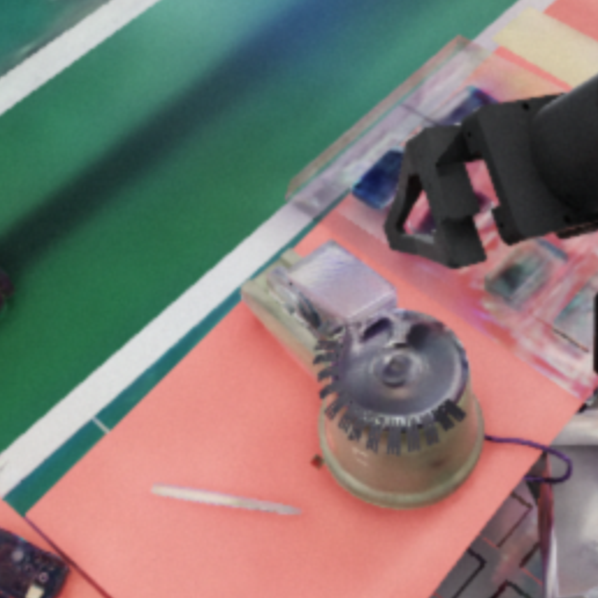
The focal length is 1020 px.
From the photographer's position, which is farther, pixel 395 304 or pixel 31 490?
pixel 31 490

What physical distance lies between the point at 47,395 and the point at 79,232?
0.20 meters

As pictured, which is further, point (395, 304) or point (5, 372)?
point (5, 372)

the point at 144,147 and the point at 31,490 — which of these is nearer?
the point at 31,490

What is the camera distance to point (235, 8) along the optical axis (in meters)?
1.26

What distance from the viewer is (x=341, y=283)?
0.83 metres

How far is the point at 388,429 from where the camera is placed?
0.77 metres

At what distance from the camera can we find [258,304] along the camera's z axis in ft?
2.96

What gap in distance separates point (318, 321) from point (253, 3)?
562 mm

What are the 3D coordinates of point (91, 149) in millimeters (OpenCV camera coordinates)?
(-234, -169, 1144)

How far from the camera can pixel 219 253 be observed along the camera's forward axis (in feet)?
3.43

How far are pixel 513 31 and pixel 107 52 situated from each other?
484 millimetres

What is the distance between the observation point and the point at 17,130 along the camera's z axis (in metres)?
1.17

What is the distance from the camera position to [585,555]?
1.18 m

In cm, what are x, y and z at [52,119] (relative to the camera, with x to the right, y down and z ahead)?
(-28.7, -20.9, 117.7)

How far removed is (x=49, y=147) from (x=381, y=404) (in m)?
0.57

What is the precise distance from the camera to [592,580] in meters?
1.13
